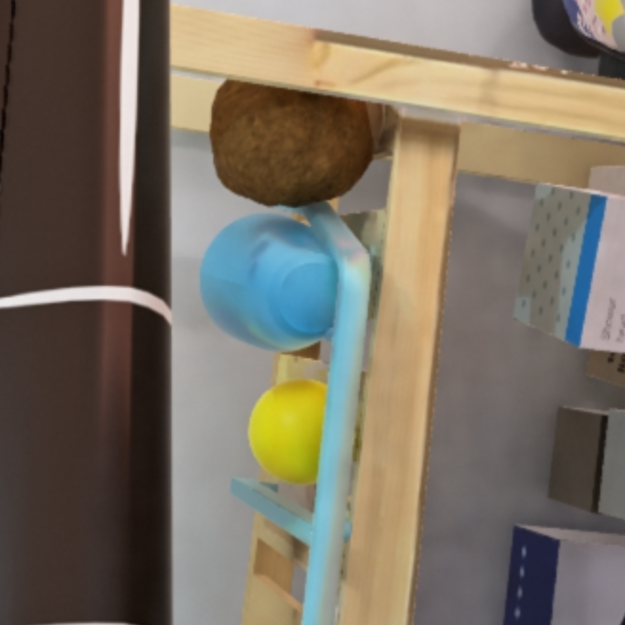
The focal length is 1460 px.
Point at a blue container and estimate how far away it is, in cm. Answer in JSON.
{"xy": [281, 302], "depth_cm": 106.8}
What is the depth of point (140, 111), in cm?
19.7
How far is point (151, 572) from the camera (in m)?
0.159
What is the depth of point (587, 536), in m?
1.401
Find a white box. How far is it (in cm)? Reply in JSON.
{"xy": [574, 256], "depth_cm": 123.7}
